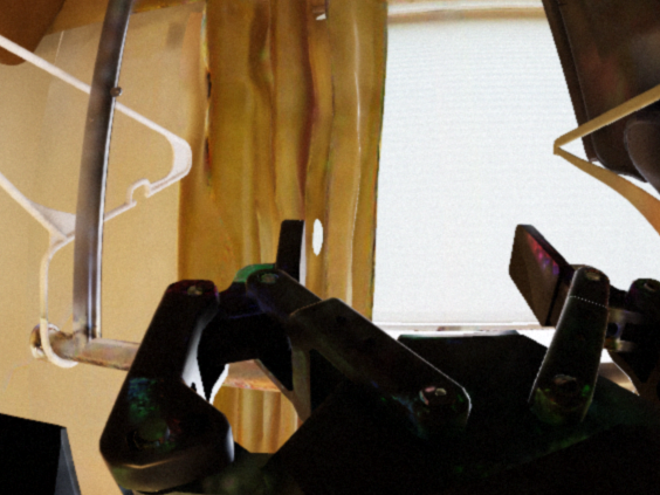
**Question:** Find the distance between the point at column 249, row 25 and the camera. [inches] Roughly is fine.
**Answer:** Around 48 in.

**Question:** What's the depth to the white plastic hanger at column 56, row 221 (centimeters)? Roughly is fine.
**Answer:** Around 32 cm.

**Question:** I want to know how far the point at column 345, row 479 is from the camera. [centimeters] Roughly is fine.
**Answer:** Around 7 cm.

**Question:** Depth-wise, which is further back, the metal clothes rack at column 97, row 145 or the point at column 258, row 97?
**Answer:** The point at column 258, row 97.

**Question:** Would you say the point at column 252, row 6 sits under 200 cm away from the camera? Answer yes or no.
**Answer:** Yes.

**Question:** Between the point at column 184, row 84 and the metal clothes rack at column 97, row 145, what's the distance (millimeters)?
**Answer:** Around 1052 mm.

